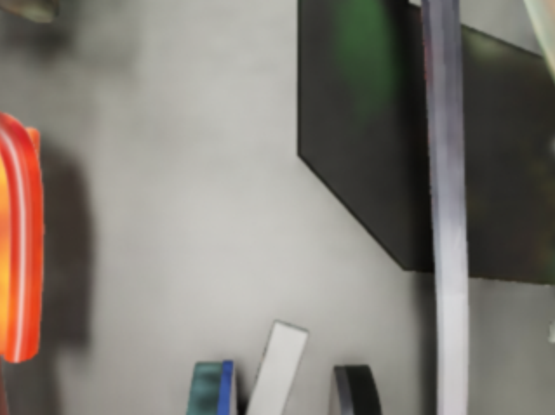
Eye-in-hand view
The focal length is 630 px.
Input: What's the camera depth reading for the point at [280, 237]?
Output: It's roughly 0.128 m from the lens.
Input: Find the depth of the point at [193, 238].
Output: Approximately 0.128 m.
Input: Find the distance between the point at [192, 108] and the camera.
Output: Its depth is about 0.126 m.
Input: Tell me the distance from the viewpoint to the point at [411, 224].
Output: Around 0.123 m.
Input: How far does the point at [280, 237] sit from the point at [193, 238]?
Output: Somewhere around 0.018 m.
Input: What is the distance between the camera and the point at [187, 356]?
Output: About 0.130 m from the camera.
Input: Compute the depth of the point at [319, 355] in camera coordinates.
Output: I'd say 0.130 m.
